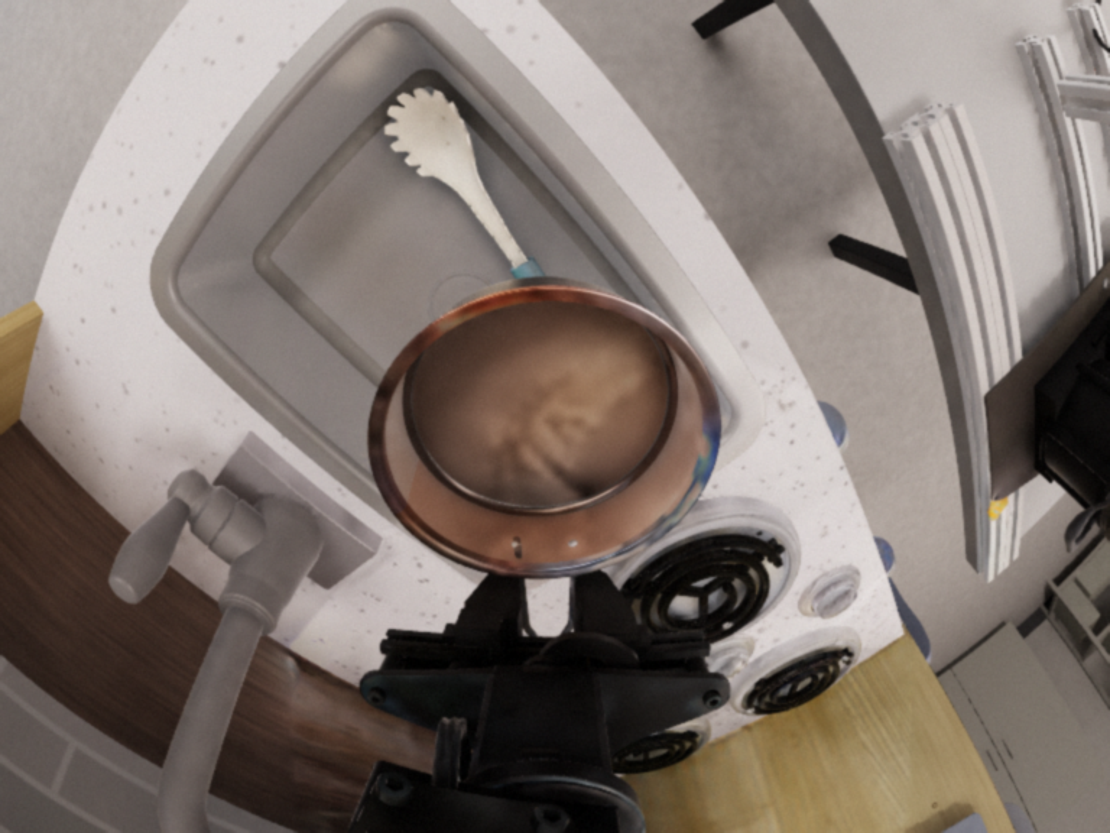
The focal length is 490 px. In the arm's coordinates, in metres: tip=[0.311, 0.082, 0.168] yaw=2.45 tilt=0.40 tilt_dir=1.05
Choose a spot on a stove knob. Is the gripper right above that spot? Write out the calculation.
Stove knob: at (839, 596)
Spot straight below the gripper: (535, 416)
Offset right in the image: about 0.213 m
Offset up in the image: about -0.113 m
Image right, in the arm's axes = (cos(yaw), sin(yaw)) = (cos(2.45), sin(2.45)) = (-0.770, 0.638)
Image up, in the arm's axes = (-sin(yaw), cos(yaw)) = (-0.638, -0.770)
Move = offset right * image right + offset up * image up = 0.213 * (-0.770, 0.638) + (-0.113) * (-0.638, -0.770) = (-0.092, 0.223) m
Goal = tip + move = (0.311, 0.082) + (-0.092, 0.223) = (0.219, 0.305) m
Length of the move = sqrt((-0.092)^2 + 0.223^2) = 0.241 m
Lined up (within 0.02 m)? 0.241 >= 0.02, so no
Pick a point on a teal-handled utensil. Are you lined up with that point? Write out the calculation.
Teal-handled utensil: at (432, 143)
Spot straight below the gripper: (535, 416)
Offset right in the image: about -0.049 m
Offset up in the image: about 0.158 m
Image right, in the arm's axes = (cos(yaw), sin(yaw)) = (cos(2.45), sin(2.45)) = (-0.770, 0.638)
Image up, in the arm's axes = (-sin(yaw), cos(yaw)) = (-0.638, -0.770)
Move = offset right * image right + offset up * image up = -0.049 * (-0.770, 0.638) + 0.158 * (-0.638, -0.770) = (-0.063, -0.153) m
Goal = tip + move = (0.311, 0.082) + (-0.063, -0.153) = (0.248, -0.071) m
Length of the move = sqrt((-0.063)^2 + (-0.153)^2) = 0.165 m
Lined up (within 0.02 m)? 0.165 >= 0.02, so no
